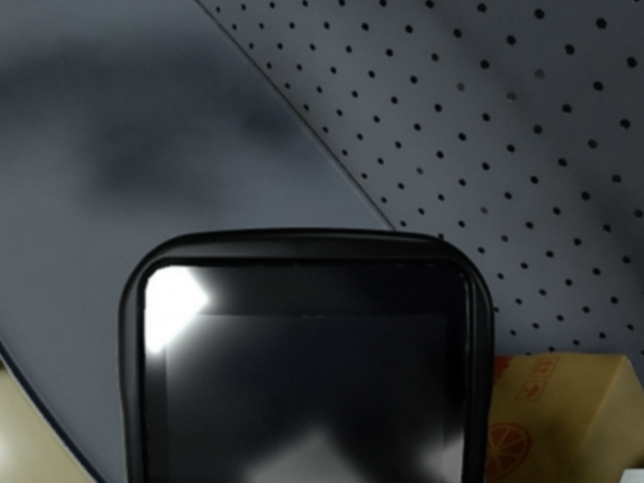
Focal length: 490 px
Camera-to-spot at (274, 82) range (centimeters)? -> 40.5
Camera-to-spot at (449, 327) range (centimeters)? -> 8.8
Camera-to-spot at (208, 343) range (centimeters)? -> 8.6
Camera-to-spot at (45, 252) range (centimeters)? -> 26.8
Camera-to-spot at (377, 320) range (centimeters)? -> 8.7
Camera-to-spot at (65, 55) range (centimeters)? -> 31.6
